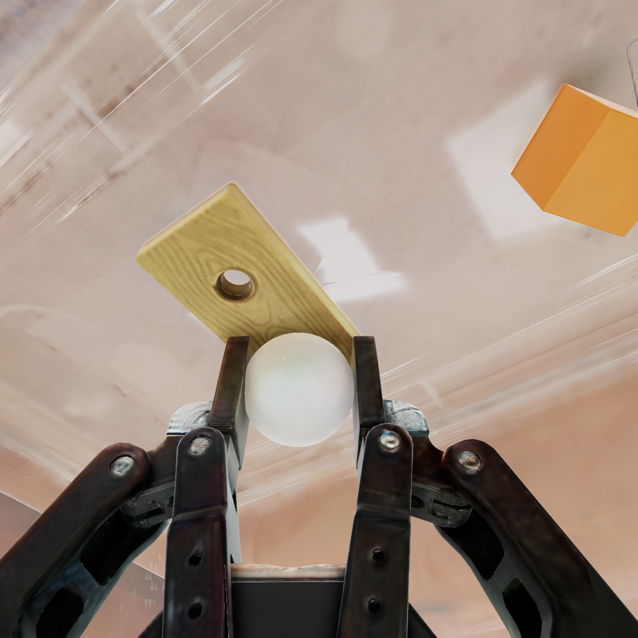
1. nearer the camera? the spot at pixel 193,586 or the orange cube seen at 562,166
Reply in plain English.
Between the spot at pixel 193,586 and the orange cube seen at 562,166, the lens is nearest to the spot at pixel 193,586.
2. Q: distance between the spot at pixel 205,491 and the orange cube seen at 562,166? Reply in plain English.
Measured in 3D, the distance from the spot at pixel 205,491 to the orange cube seen at 562,166 is 4.5 in.
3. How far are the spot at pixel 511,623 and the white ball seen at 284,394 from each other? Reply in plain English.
The distance separating the spot at pixel 511,623 and the white ball seen at 284,394 is roughly 3.0 in.
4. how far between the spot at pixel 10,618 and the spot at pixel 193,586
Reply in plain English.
The spot at pixel 10,618 and the spot at pixel 193,586 sit about 1.3 in from each other.
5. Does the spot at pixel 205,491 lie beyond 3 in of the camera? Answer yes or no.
yes
